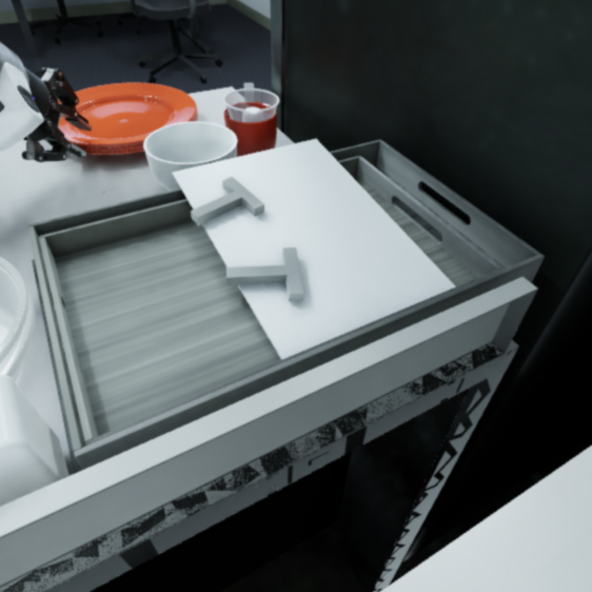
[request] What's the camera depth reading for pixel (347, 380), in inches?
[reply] 15.4
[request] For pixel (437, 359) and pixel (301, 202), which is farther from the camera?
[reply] pixel (301, 202)
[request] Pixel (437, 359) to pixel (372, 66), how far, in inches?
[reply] 17.2
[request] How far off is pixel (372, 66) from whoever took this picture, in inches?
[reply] 25.6
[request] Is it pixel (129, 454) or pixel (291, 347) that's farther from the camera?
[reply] pixel (291, 347)
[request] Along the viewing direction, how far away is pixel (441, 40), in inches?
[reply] 20.6
